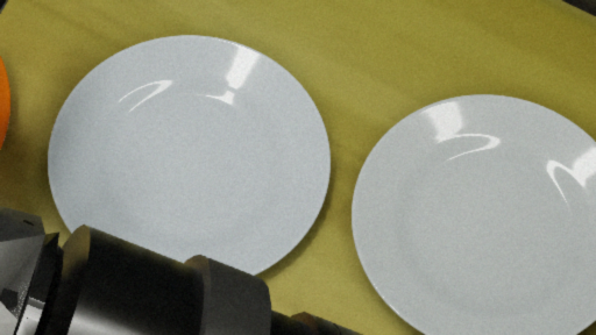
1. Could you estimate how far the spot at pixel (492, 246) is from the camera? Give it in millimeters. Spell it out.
Nine hundred forty-eight millimetres
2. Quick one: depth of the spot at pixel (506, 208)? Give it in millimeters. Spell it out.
Nine hundred fifty-seven millimetres
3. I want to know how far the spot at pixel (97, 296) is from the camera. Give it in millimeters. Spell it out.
Three hundred eighty-seven millimetres
